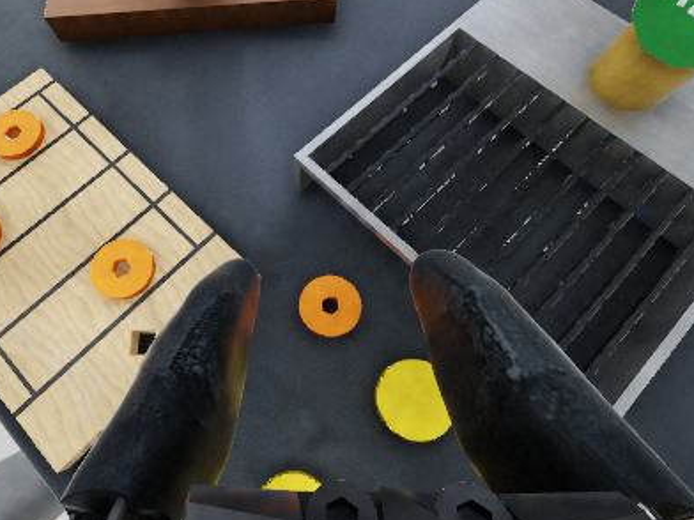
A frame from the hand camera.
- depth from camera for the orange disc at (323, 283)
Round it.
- 15 centimetres.
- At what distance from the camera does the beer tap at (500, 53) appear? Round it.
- 17 centimetres.
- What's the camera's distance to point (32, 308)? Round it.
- 12 centimetres.
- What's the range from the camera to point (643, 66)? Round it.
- 16 centimetres.
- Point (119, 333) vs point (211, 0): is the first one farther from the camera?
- No.
